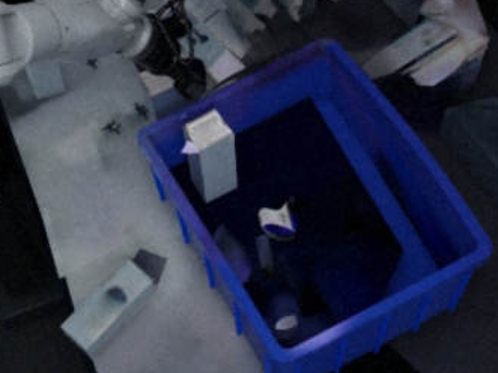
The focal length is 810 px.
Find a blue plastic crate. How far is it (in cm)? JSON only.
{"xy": [444, 235], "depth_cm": 146.1}
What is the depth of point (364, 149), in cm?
168.3
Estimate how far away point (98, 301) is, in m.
1.527
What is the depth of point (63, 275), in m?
1.638
